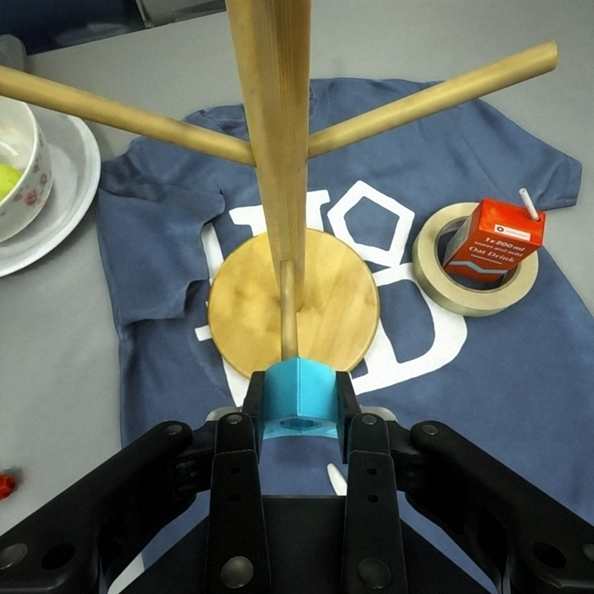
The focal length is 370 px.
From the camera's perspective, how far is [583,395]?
1.072 ft

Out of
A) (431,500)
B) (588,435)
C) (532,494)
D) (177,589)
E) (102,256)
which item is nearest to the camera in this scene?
(177,589)

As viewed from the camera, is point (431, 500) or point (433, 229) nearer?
point (431, 500)

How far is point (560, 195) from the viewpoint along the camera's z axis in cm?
39.0

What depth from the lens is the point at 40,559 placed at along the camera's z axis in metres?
0.074

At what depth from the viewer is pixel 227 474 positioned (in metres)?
0.092

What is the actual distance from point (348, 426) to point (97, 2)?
98.6 centimetres

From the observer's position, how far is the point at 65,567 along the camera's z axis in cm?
7.2

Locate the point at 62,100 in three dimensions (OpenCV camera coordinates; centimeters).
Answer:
(-7.8, -6.5, 12.2)

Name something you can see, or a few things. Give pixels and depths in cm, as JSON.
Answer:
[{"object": "red drink carton", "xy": [499, 249], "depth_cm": 30.4}, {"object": "light blue clothespin", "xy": [315, 390], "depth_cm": 14.2}, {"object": "wooden stand", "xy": [263, 314], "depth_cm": 34.4}]

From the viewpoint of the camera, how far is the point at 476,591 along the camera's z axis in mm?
70

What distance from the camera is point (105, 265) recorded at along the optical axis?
0.371 m

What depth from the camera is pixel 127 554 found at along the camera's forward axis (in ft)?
0.325

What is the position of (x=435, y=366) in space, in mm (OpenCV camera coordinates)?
(128, 65, 339)

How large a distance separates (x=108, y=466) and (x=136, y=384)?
0.806 ft

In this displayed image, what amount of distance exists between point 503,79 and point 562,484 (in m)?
0.329

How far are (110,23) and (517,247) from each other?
921 mm

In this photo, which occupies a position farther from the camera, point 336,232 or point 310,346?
point 336,232
